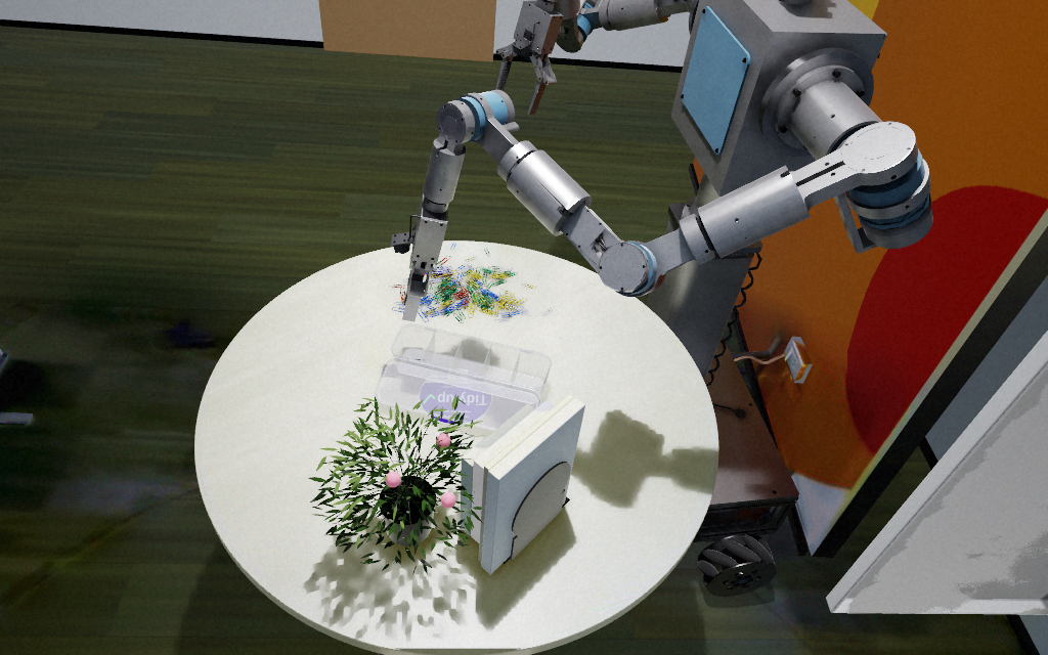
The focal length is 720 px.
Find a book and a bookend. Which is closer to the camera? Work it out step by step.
Book: pixel (519, 466), depth ≈ 90.2 cm
Bookend: pixel (528, 526), depth ≈ 104.4 cm
Comparison: 90.2 < 104.4
Answer: book
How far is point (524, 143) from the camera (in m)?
0.979
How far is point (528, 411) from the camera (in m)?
1.036
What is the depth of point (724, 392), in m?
1.909
